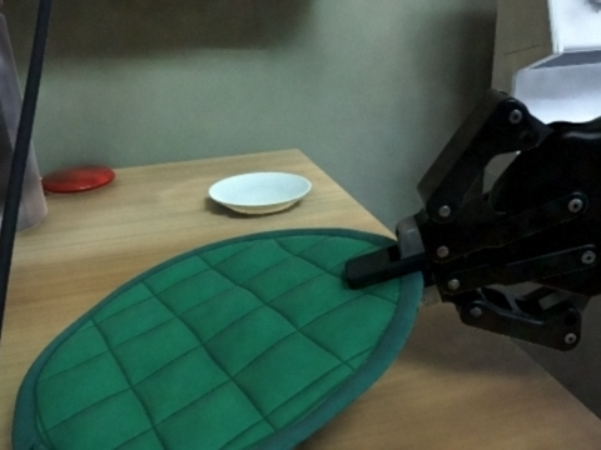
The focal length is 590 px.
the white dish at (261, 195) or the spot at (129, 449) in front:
the spot at (129, 449)
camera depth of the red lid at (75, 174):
62.5 centimetres
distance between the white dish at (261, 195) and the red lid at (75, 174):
20.9 centimetres
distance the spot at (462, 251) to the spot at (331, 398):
9.2 centimetres
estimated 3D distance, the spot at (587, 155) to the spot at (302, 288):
13.8 centimetres
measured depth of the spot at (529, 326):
27.2 centimetres
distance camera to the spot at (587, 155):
24.3 centimetres
